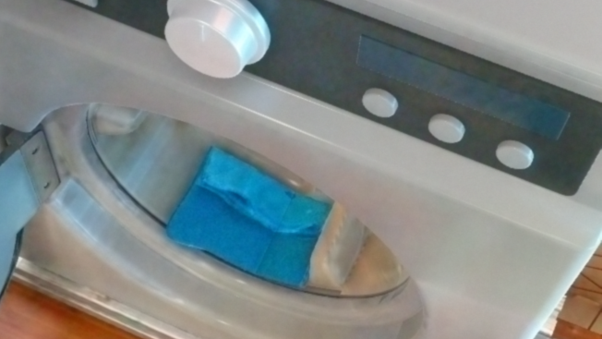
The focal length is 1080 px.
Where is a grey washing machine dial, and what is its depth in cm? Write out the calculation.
Location: (208, 29)
Endpoints: (164, 32), (269, 32)
Size in pixels = 269 - 164 = 105 px
Physical size ~ 4.7 cm
Depth = focal length * physical size / size in pixels = 1080 * 4.7 / 105 = 48.3 cm
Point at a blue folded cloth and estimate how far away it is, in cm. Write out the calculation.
Location: (232, 228)
Endpoints: (231, 263), (272, 179)
Size in pixels = sqrt((272 - 231)**2 + (263 - 179)**2) = 93 px
Physical size ~ 7.3 cm
Depth = focal length * physical size / size in pixels = 1080 * 7.3 / 93 = 84.8 cm
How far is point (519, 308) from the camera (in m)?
0.57
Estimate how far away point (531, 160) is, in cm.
47.4
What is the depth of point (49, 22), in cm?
54.5
